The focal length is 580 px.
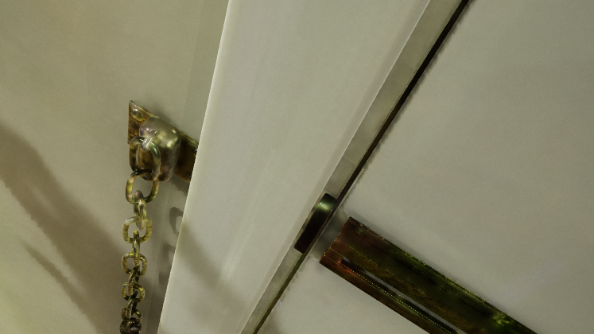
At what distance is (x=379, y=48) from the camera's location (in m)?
0.139

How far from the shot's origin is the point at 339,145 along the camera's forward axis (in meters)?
0.171

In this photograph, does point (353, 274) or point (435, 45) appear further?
point (353, 274)

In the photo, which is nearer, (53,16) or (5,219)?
(53,16)

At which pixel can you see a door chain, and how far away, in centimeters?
(129, 324), 35.8 centimeters

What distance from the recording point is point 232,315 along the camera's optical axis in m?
0.289

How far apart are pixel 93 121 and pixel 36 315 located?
37.5 cm

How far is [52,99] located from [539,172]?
20.1cm

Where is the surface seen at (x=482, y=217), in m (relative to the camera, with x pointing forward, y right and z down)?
(0.174, 0.056, 0.015)

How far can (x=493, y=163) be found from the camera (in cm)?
15.8

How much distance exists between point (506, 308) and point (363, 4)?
0.122 m

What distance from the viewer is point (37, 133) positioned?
0.926 ft

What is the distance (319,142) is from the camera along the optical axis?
17.1 centimetres

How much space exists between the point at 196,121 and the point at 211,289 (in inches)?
3.79

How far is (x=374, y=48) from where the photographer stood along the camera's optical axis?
0.139 meters

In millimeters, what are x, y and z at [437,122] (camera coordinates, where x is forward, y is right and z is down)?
(158, 39, -12)

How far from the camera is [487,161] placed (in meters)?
0.158

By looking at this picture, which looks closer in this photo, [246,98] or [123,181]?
[246,98]
